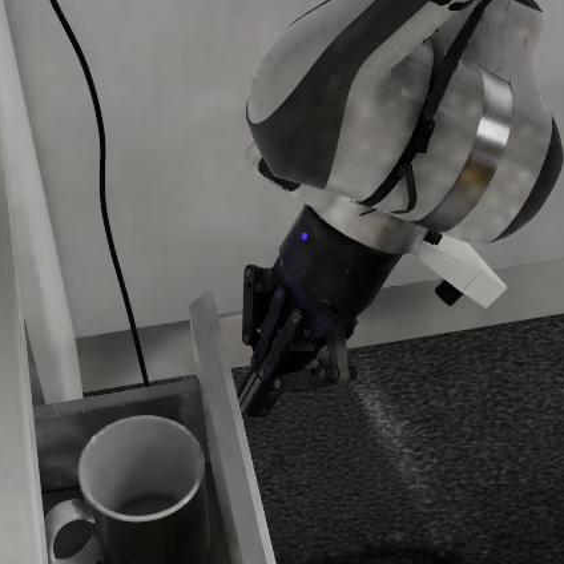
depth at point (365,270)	0.920 m
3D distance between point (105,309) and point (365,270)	1.033 m
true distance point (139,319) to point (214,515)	0.906 m
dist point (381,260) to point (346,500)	1.018 m
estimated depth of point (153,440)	1.006 m
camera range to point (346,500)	1.886 m
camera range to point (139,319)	1.937 m
